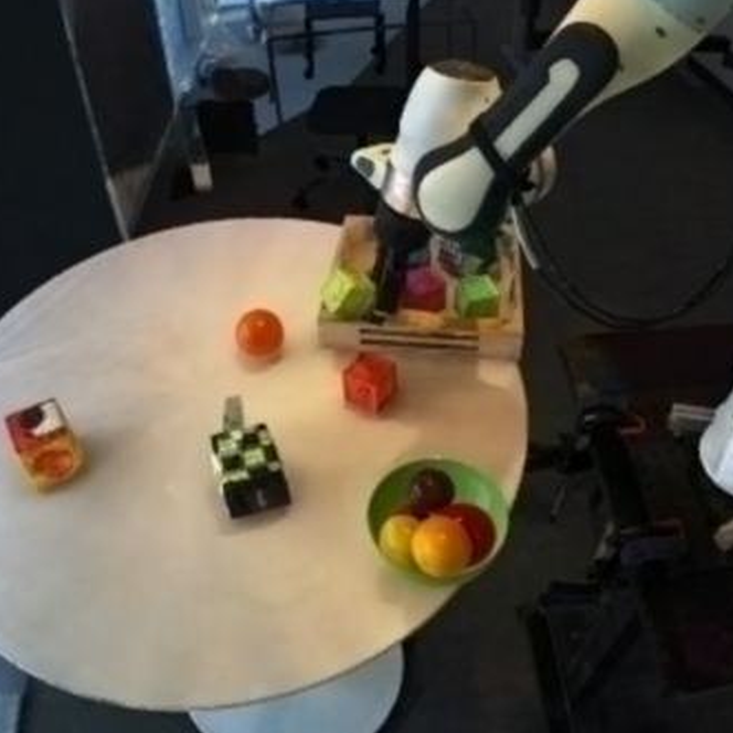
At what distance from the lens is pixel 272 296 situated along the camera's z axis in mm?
1143

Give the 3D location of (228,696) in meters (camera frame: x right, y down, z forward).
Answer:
(-0.147, 0.351, 0.682)

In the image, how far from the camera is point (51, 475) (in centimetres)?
86.7

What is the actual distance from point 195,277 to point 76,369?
10.71 inches

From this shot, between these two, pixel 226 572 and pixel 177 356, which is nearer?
pixel 226 572

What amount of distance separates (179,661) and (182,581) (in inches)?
4.01

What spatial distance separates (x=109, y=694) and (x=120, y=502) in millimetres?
262

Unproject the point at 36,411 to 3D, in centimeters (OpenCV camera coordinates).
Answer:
(-43.8, 6.2, 86.4)

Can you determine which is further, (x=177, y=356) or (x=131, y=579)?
(x=177, y=356)

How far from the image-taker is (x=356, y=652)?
717 mm

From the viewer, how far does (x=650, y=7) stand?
0.496 m

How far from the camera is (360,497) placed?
2.827ft

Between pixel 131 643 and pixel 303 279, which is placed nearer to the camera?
pixel 131 643

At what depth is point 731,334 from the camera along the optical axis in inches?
43.02

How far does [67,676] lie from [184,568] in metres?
0.193

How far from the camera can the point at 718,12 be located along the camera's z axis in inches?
19.29

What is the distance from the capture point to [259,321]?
995 millimetres
